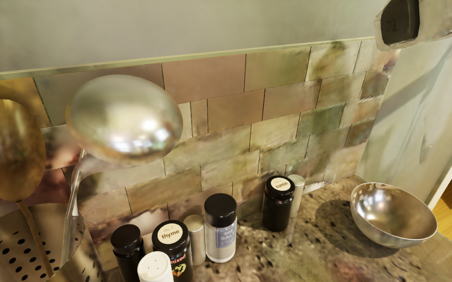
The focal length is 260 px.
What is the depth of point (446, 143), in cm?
76.5
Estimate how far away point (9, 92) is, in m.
0.222
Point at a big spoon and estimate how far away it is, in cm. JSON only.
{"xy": [26, 136], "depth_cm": 21.6}
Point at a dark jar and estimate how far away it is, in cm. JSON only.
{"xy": [281, 196], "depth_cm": 39.3}
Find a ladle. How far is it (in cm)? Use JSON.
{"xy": [103, 116], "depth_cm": 17.3}
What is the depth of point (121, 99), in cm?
18.2
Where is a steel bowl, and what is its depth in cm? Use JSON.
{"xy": [386, 211], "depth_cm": 46.3}
